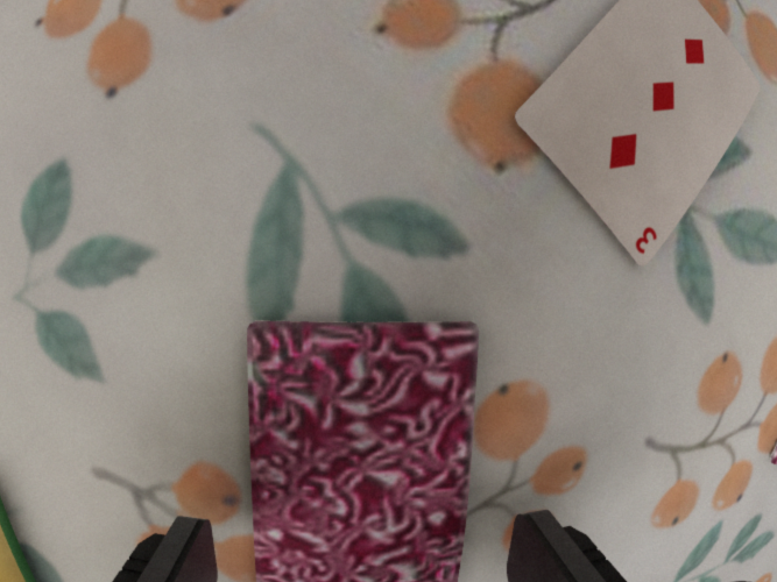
What distance is the card at 368,420 from the robot's fingertips? [millimetres]
about 33 mm
Using the camera on my hand, how far up or down is the surface at 115,7 from where I point? [millimetres]
up 138 mm
Please tell me the depth of the surface at 115,7 as seen from the camera. [millimetres]
about 114 mm
Which way is the surface at 115,7, left or right of the gripper jaws?
left
Please give the horizontal and the vertical move that line up the jaws with the surface at 15,129. [millimetres]
left 100 mm; up 104 mm
